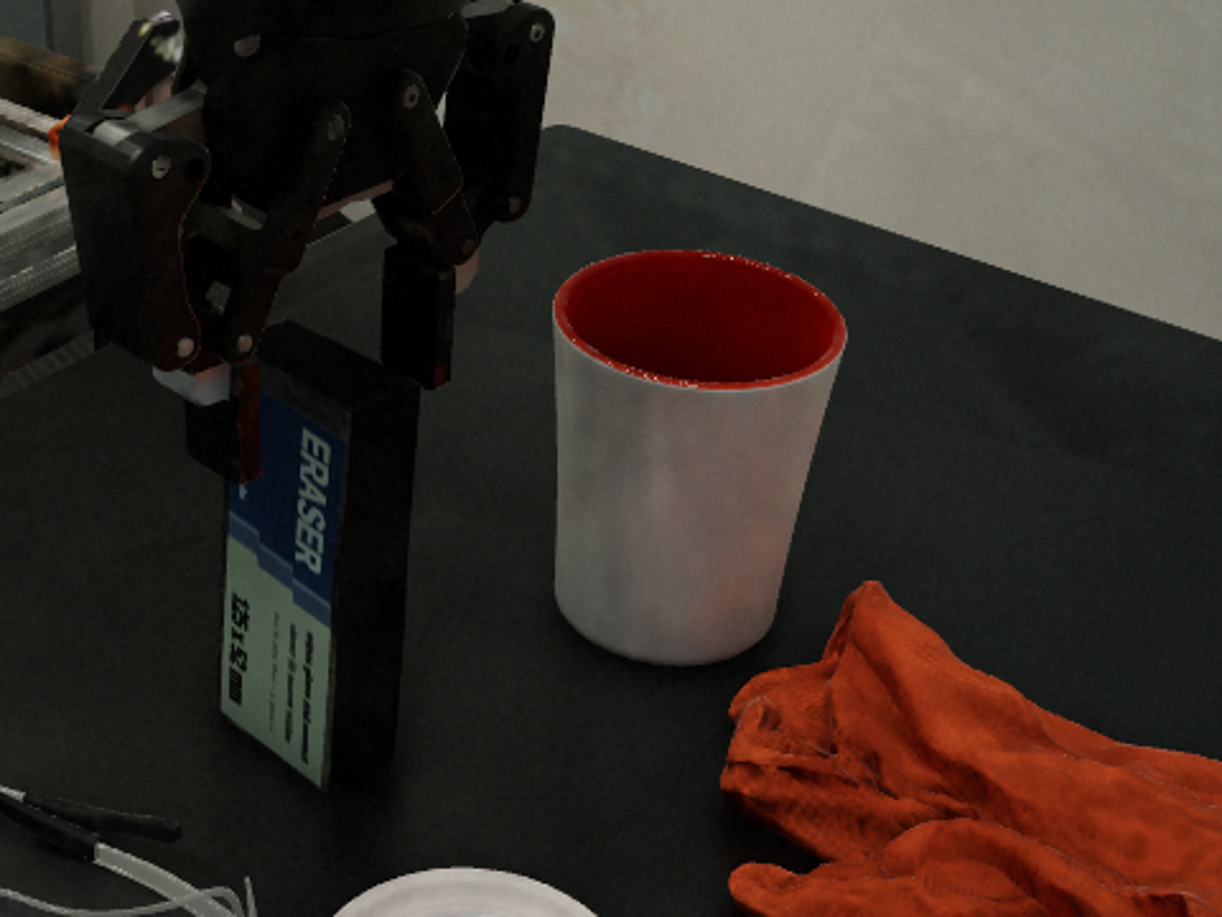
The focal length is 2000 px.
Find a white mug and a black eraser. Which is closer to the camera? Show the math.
White mug: pixel (655, 370), depth ≈ 67.0 cm
Black eraser: pixel (294, 579), depth ≈ 56.4 cm
Compare the depths: 56.4 < 67.0
Closer to the camera: black eraser
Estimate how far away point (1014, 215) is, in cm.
156.0
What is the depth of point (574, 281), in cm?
63.2
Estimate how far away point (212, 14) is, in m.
0.45
